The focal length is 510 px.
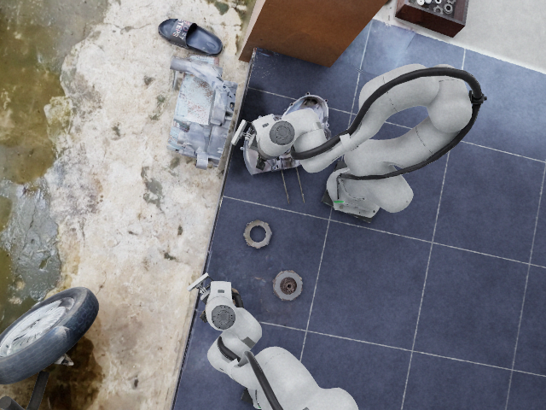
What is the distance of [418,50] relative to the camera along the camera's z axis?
2075 mm

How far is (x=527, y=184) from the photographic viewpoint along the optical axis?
210.0cm

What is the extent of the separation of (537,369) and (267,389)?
142.2cm

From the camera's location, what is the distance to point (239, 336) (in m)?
1.469

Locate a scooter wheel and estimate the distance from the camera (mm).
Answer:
(60,319), 1658 mm

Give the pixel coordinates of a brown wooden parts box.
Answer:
[450, 26]

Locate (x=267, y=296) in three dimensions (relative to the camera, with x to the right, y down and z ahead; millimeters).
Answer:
(-21, 336, 1881)

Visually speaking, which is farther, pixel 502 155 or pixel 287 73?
pixel 502 155

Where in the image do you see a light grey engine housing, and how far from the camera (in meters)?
(193,141), 1.877 meters

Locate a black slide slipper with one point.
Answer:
(209, 45)

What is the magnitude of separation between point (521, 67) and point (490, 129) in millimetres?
319

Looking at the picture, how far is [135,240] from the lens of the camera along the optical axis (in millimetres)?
1983

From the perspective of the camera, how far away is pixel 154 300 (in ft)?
6.503

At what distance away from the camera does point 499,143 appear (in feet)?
6.859

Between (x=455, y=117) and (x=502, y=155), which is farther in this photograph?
(x=502, y=155)

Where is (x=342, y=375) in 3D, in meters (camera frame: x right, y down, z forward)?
(0.257, 0.630, 1.910)

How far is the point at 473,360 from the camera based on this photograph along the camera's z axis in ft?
6.581

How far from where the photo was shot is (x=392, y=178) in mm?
1568

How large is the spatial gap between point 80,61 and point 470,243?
5.522ft

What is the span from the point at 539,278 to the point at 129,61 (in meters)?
1.845

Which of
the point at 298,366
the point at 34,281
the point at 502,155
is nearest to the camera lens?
the point at 298,366
